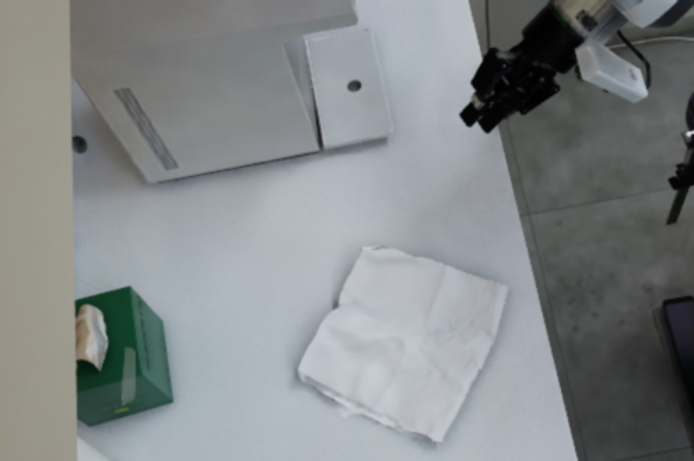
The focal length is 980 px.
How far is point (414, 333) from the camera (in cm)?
121.2
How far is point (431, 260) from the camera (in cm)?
121.8
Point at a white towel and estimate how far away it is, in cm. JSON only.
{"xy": [375, 340], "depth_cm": 120.0}
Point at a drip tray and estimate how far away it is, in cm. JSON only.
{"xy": [358, 119], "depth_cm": 133.3}
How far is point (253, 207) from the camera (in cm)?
131.5
